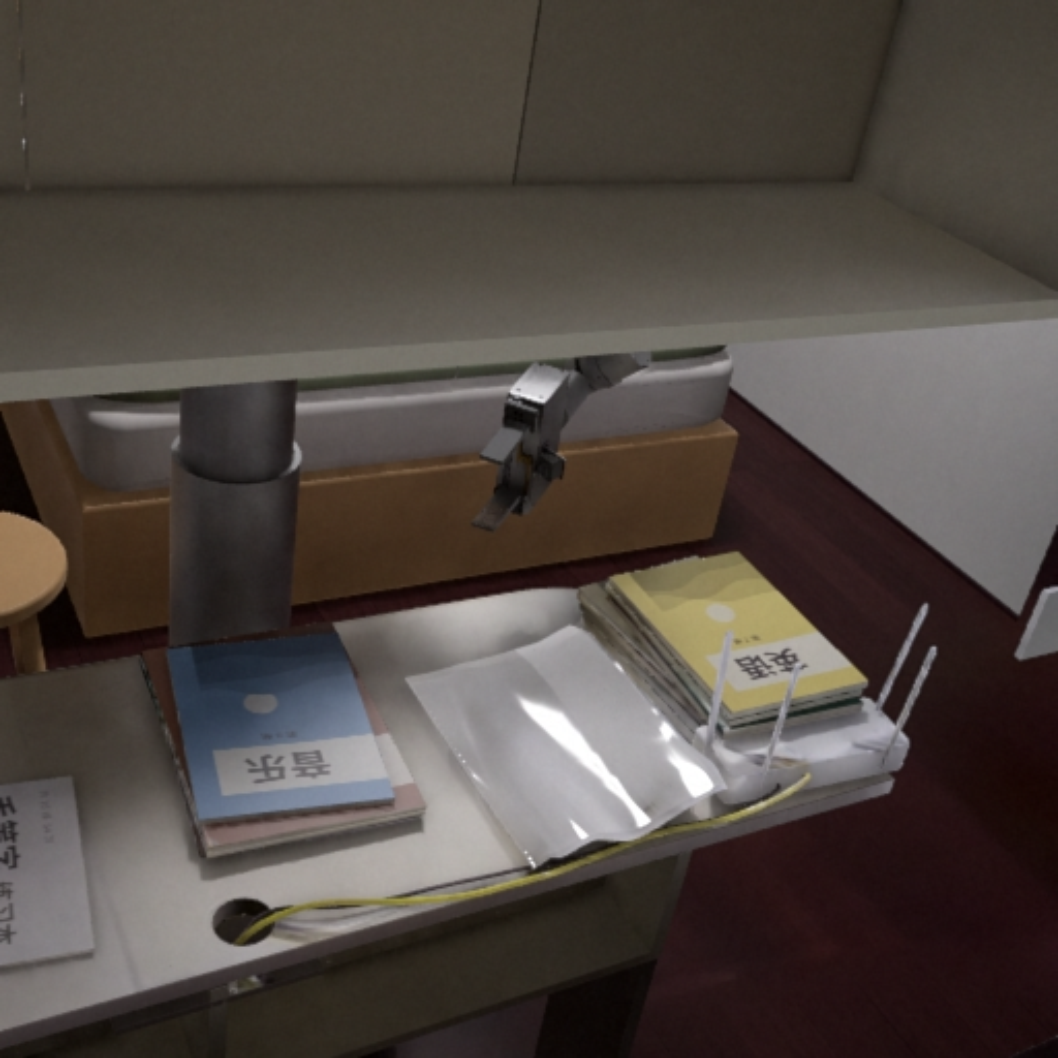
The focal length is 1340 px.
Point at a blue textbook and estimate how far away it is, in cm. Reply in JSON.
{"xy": [284, 744], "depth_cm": 132.3}
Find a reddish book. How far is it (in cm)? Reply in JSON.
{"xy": [389, 753], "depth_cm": 134.5}
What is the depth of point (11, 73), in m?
0.932
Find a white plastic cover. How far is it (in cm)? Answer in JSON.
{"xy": [530, 749], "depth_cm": 138.6}
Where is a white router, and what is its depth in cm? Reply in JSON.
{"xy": [784, 759], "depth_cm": 139.5}
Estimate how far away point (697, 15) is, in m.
1.159
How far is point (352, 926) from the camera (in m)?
1.177
